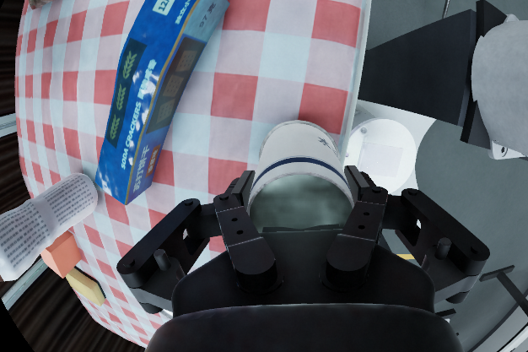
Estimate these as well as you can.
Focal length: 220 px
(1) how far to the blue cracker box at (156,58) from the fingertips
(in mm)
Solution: 139 mm
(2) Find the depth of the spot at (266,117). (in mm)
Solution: 197 mm
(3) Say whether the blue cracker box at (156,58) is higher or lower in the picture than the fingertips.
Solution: higher
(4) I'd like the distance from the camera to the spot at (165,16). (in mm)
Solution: 126 mm
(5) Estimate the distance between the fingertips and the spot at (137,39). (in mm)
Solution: 166 mm
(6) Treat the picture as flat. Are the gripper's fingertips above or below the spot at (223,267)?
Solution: above
